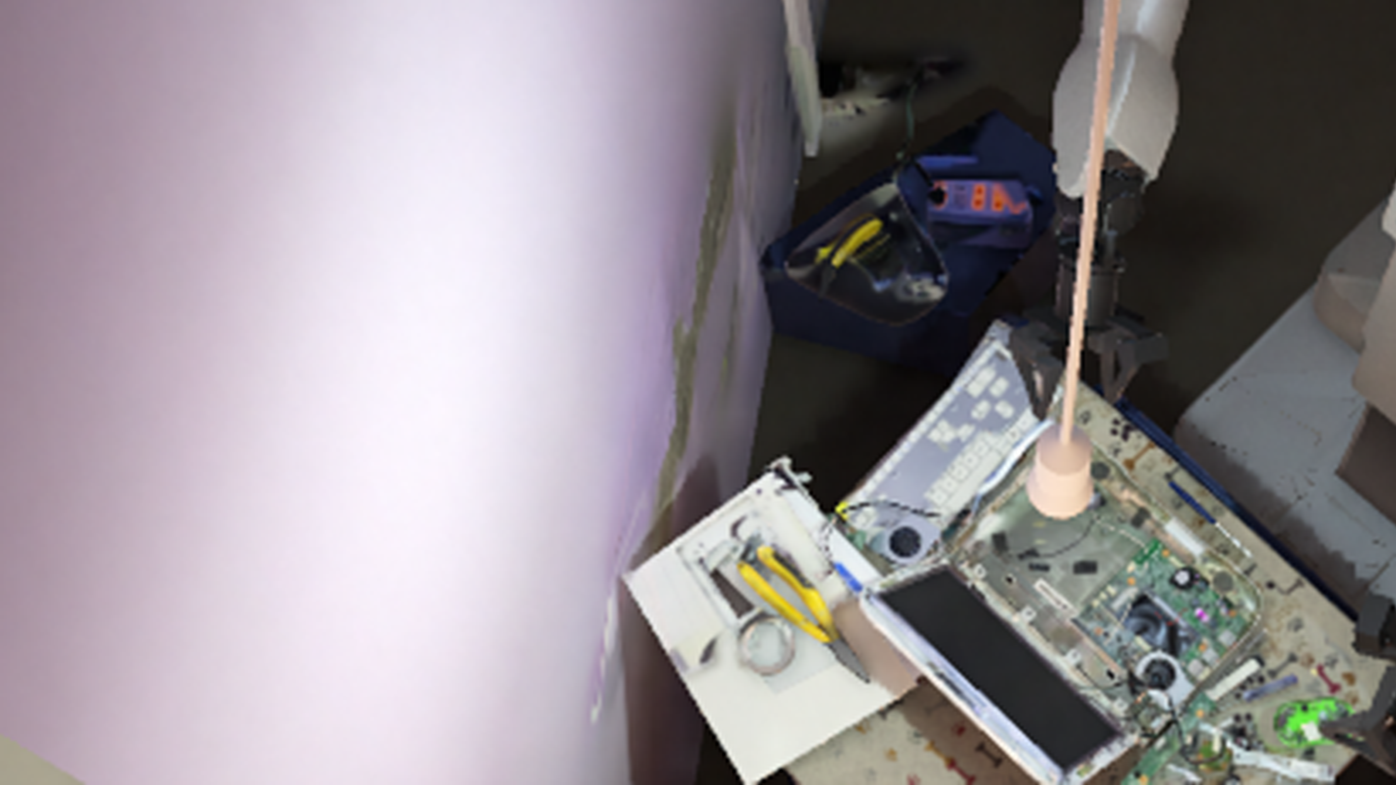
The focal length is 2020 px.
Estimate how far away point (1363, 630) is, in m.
1.73
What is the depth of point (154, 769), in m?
1.00
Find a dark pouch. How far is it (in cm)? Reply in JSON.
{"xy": [871, 280], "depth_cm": 265.5}
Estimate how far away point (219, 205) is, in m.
1.01
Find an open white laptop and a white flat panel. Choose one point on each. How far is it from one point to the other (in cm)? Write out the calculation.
Open white laptop: at (1013, 643), depth ≈ 192.4 cm
White flat panel: at (762, 735), depth ≈ 193.9 cm
Difference across the image ≈ 25.8 cm
Depth difference = 193.9 - 192.4 = 1.5 cm
Distance = √(difference across the image² + depth difference²) = √(25.8² + 1.5²) = 25.8 cm
